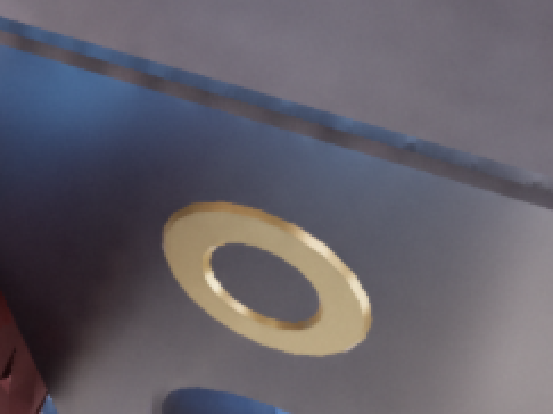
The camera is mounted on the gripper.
depth reading for point (76, 249):
5 centimetres
depth reading for point (217, 235):
4 centimetres
depth reading for point (230, 292):
5 centimetres
depth reading for point (108, 412):
7 centimetres
depth reading for point (390, 396):
5 centimetres
